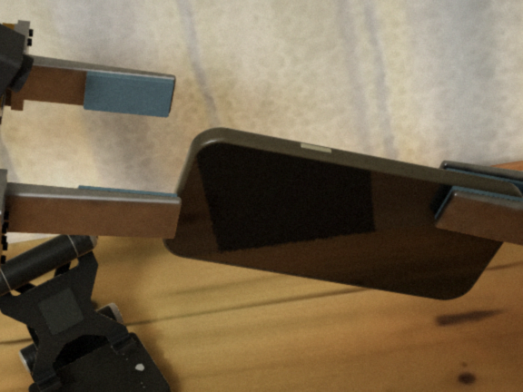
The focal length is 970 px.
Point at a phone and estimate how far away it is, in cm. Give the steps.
Location: (330, 240)
Opposite edges: (175, 186), (499, 249)
Size in the image = sqrt((499 - 175)^2 + (249 - 186)^2) = 330 px
True size ≈ 16.8 cm
Distance = focal length * true size / size in the image = 970 * 16.8 / 330 = 49.4 cm
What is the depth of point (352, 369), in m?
0.738
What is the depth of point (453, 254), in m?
0.488
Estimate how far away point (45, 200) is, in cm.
40.2
